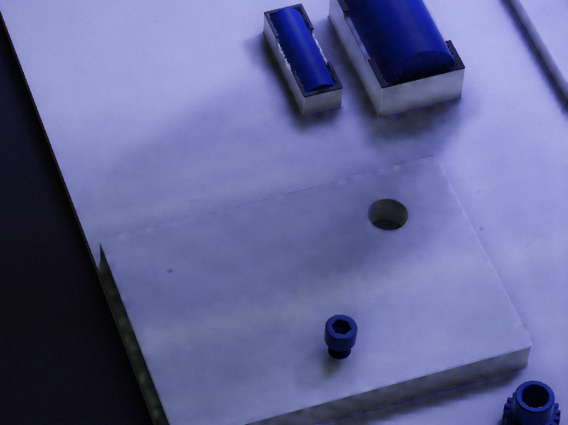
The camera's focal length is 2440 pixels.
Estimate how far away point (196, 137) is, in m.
1.064
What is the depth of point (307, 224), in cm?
101.5
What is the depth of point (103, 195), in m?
1.041
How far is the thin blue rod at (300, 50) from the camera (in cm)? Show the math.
True span ≈ 1.4 cm
Opposite edges: (286, 58), (314, 44)
Span in the image = sqrt((314 - 286)^2 + (58 - 44)^2) = 31 px
Distance from the camera = focal length * true span / span in the image = 2440 * 1.4 / 31 = 110.2 cm
